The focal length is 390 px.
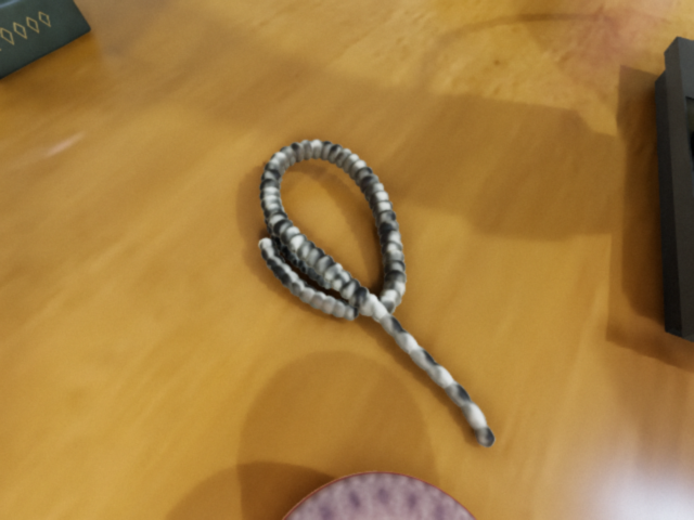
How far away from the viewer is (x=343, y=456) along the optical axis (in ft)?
0.437

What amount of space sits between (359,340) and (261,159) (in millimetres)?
104

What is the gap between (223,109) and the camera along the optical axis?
21.4 centimetres

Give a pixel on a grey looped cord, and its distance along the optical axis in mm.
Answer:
[323, 275], 152 mm

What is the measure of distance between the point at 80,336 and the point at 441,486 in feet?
0.457

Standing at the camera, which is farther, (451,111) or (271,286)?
(451,111)

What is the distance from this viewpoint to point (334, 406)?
0.141m

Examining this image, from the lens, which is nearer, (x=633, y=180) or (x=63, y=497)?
(x=63, y=497)

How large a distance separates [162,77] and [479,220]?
19.1 centimetres

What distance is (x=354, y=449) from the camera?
134 mm

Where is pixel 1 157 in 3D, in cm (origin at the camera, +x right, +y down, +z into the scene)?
(-16.3, -4.8, 18.6)

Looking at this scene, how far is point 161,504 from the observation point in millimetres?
122

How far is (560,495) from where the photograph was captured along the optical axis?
0.434 feet

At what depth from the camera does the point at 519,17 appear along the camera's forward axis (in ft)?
0.943

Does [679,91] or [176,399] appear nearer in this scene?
[176,399]

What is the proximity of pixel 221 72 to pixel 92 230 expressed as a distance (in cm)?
12.0

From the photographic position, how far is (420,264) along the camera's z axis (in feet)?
0.570

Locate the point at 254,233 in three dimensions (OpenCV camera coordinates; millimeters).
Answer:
(-41, -12, 175)
